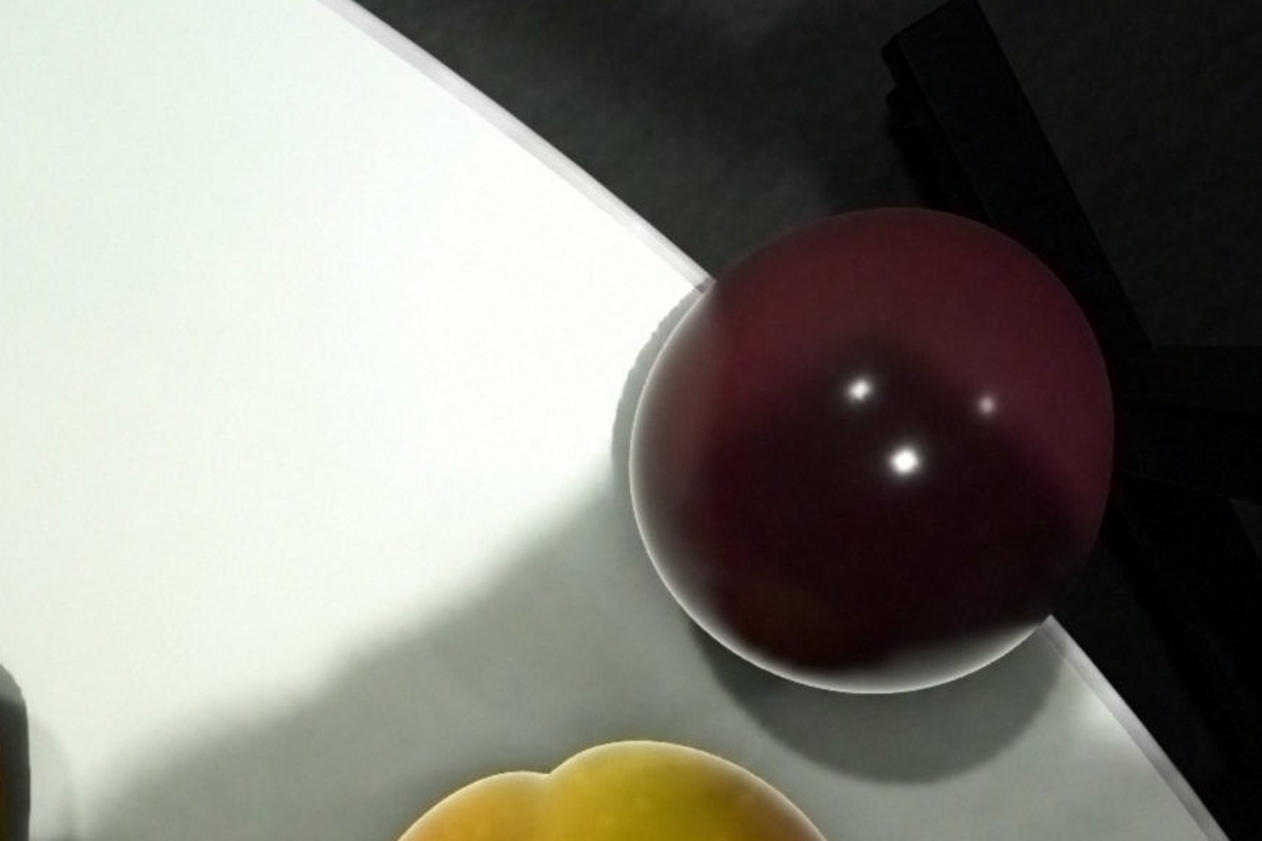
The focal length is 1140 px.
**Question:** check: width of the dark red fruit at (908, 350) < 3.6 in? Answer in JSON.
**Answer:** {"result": true}

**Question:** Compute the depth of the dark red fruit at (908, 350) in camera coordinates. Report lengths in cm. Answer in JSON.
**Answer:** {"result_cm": 10.7}

